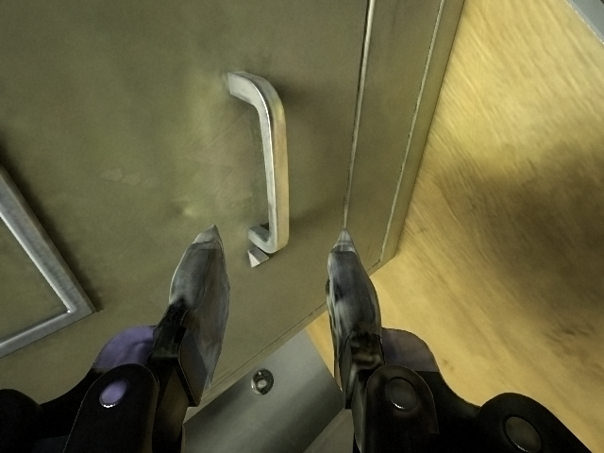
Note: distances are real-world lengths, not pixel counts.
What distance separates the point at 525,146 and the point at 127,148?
0.289 meters

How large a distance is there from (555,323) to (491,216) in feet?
0.389

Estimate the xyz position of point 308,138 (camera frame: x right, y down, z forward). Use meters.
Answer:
(0.004, -0.056, 0.178)

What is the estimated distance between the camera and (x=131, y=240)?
0.130 metres

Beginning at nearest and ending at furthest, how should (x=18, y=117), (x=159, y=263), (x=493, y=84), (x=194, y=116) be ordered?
(x=18, y=117) < (x=194, y=116) < (x=159, y=263) < (x=493, y=84)

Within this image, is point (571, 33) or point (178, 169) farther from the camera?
point (571, 33)

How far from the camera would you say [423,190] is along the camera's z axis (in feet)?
1.055

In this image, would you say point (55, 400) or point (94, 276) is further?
point (94, 276)

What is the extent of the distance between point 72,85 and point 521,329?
1.324ft

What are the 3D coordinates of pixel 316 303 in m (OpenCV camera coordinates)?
(0.015, 0.079, 0.288)

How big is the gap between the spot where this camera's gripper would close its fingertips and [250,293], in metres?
0.116

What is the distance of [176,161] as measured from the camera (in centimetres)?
12.8

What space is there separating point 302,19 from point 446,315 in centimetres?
36.4

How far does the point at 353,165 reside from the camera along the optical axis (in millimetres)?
225

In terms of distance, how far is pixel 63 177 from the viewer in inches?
4.06

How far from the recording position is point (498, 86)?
0.235 m

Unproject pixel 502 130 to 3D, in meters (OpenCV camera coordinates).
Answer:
(0.175, -0.083, 0.245)

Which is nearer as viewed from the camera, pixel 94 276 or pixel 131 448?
pixel 131 448

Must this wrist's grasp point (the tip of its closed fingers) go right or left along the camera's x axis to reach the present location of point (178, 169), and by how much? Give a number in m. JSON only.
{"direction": "left", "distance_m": 0.050}

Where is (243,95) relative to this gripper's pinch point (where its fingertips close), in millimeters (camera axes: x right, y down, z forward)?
(-19, -68, 23)

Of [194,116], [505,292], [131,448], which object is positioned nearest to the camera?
[131,448]

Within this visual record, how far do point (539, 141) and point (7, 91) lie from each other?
318 millimetres

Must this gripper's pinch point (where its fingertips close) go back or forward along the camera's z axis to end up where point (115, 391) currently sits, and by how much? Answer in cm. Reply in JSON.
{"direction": "back", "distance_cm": 5.2}

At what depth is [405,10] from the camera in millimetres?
187

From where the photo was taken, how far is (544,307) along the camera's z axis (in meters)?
0.274

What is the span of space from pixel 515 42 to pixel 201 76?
0.243 metres

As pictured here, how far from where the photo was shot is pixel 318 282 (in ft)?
0.890
